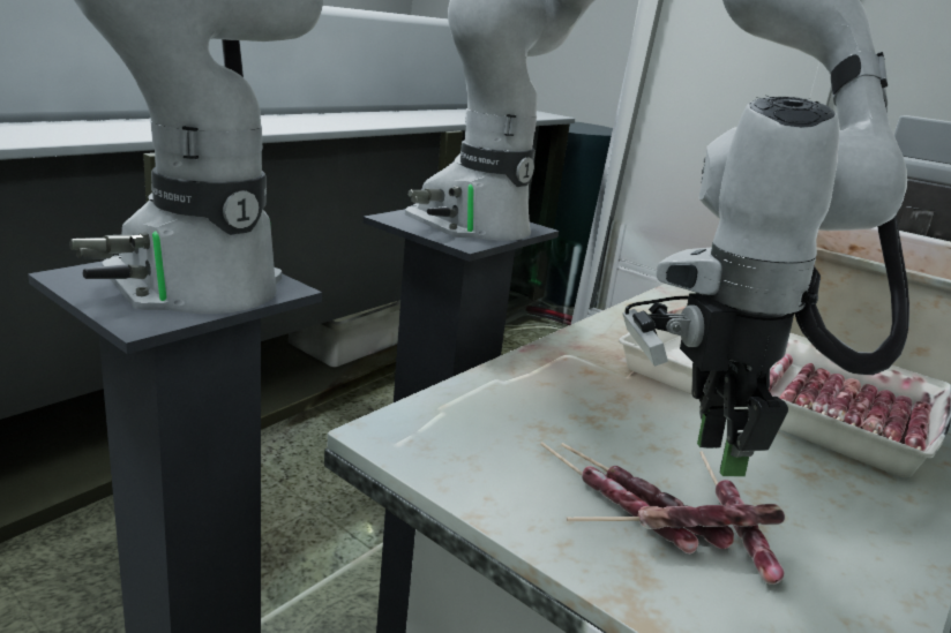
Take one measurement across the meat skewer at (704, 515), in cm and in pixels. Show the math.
Physical size ≈ 21.8 cm
Endpoints: (566, 519), (784, 514)
Size in the image = √((784 − 566)² + (519 − 514)²) = 218 px
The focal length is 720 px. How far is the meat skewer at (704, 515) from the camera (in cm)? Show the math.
Depth = focal length × physical size / size in the image = 720 × 21.8 / 218 = 72.0 cm
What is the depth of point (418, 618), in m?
0.979
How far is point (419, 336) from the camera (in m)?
1.257
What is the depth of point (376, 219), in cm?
119.7
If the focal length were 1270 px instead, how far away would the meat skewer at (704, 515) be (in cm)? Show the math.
Depth = focal length × physical size / size in the image = 1270 × 21.8 / 218 = 127.0 cm
